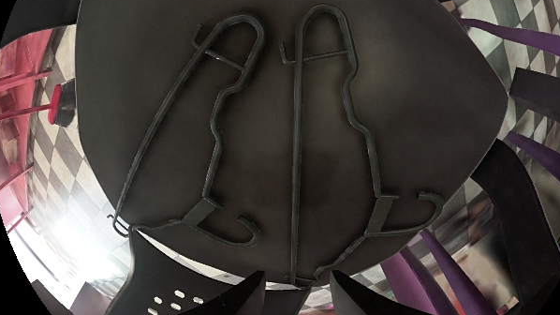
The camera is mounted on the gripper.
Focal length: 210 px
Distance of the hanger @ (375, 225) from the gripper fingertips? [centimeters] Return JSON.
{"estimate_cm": 13.3}
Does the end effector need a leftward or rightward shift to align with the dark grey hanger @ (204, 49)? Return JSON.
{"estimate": "left"}
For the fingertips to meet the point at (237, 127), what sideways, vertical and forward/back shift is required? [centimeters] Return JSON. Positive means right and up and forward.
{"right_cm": -4.8, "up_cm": 7.4, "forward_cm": 7.8}
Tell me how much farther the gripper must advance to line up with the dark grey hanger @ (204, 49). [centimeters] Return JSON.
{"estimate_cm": 4.2}
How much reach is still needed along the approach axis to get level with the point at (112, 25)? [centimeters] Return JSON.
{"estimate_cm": 2.7}
